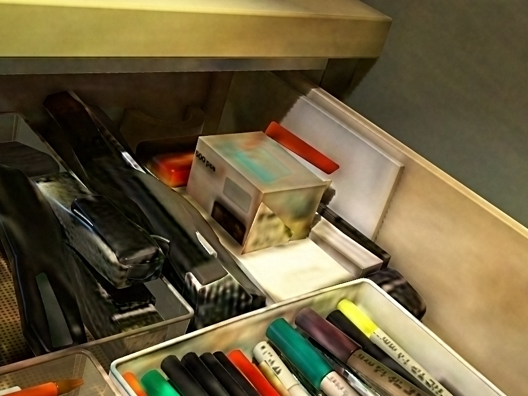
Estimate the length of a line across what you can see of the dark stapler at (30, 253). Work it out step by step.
Real size ≈ 3.8 cm
Edges: (9, 260), (63, 245)
Apparent size = √((63 - 9)² + (260 - 245)²) = 56 px
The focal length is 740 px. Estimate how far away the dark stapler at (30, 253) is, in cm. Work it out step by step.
Distance from the camera = focal length × real size / apparent size = 740 × 3.8 / 56 = 50.2 cm
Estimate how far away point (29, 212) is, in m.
0.53
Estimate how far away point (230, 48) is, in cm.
55.8
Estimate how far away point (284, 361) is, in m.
0.51
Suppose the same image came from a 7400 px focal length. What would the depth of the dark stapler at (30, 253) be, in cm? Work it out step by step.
Distance from the camera = focal length × real size / apparent size = 7400 × 3.8 / 56 = 502.1 cm
